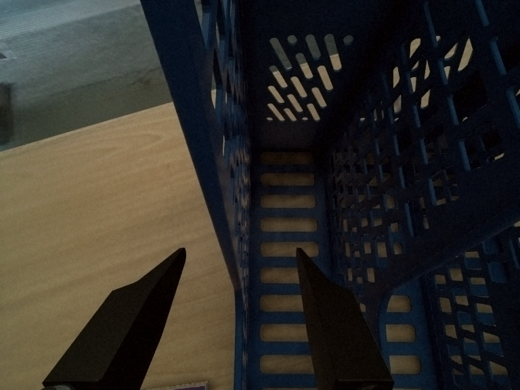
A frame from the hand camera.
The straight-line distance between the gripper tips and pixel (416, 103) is 0.103 meters.
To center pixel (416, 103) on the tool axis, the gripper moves 0.079 meters to the right and 0.061 meters up.
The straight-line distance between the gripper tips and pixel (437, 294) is 0.193 meters.
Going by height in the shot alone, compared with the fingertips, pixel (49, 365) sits lower.
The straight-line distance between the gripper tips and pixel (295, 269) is 0.137 meters.
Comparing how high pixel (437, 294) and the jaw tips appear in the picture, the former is lower.
